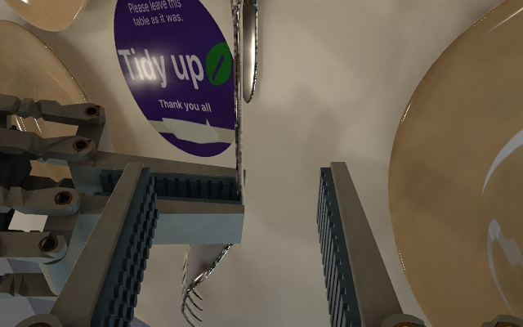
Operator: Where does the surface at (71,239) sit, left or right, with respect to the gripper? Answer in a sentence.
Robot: With the gripper as reference, the surface at (71,239) sits to the left.
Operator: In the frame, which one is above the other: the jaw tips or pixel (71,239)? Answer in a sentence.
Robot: In the frame, the jaw tips are above pixel (71,239).
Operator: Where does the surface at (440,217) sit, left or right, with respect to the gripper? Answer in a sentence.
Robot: With the gripper as reference, the surface at (440,217) sits to the right.
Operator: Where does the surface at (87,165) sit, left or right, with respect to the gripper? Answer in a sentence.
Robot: With the gripper as reference, the surface at (87,165) sits to the left.
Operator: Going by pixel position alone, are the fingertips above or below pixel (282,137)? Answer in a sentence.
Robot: The fingertips appear below pixel (282,137) in the picture.
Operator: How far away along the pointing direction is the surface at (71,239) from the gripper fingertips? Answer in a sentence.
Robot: Along where the gripper points, the separation between its tips and the surface at (71,239) is 0.3 inches.
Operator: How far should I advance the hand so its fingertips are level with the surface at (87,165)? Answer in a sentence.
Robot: The gripper's remaining advance to be level with the surface at (87,165) is 1.5 inches.
